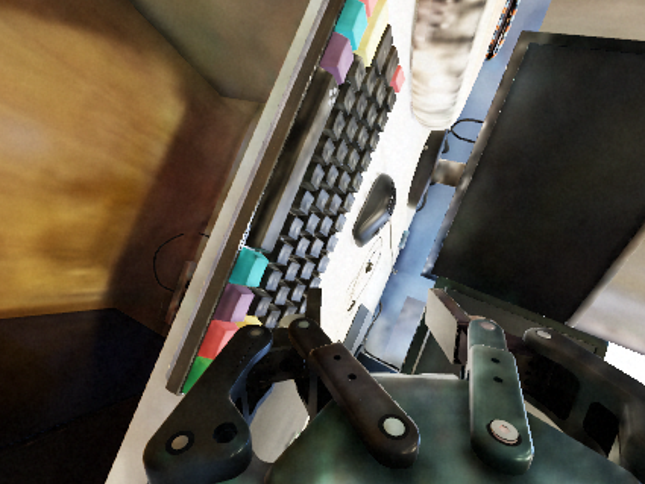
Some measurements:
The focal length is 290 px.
Does the black computer mouse at 369,226 lie farther from the camera than the surface at 120,208? True or false?
False
Out of the black rectangular panel at 530,217 and the round wood slice at 453,55, which is closer in?
The round wood slice
Is it the case that the black keyboard at 336,96 is closer to the camera than the surface at 601,123? True or false?
True
Under 400 mm from the camera, the surface at 319,204? True or false?
True
I'd like to know how much farther the surface at 138,235 is than the surface at 419,154 from where the camera is. In millimeters, please.
265 mm
What distance is the surface at 428,219 from the camera at (millimeters)?
928 mm
Length of the straight line joining the black keyboard at 336,96 and the black rectangular panel at 530,217 (millimeters)?
638 mm
Roughly how far is the black computer mouse at 369,226 from the round wood slice at 453,55 in the actual scene (millimeters)?
216 mm
